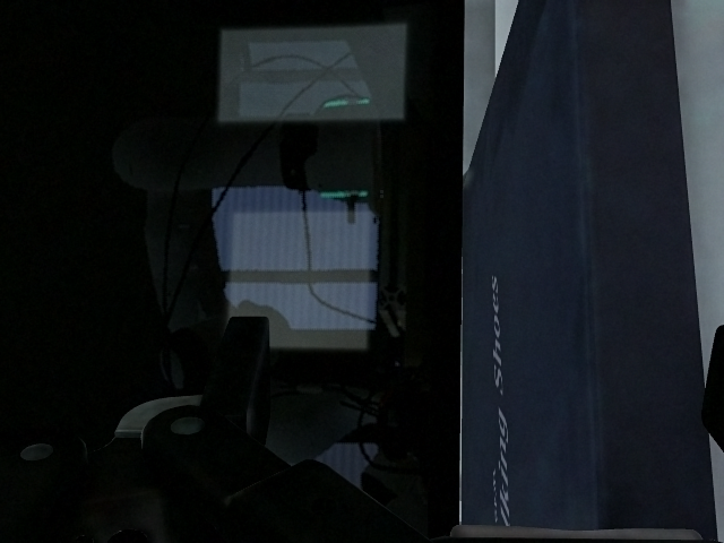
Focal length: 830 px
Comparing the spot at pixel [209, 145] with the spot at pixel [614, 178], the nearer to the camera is the spot at pixel [614, 178].
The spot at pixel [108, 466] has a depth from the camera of 4.4in.
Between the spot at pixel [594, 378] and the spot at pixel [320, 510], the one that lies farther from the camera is the spot at pixel [594, 378].
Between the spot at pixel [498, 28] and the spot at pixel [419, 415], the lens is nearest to the spot at pixel [419, 415].
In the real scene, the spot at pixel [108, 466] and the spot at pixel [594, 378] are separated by 4.9in, point to point.
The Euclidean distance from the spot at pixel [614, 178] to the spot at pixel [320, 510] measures 5.9in.
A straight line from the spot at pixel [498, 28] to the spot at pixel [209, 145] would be 11.7in long.
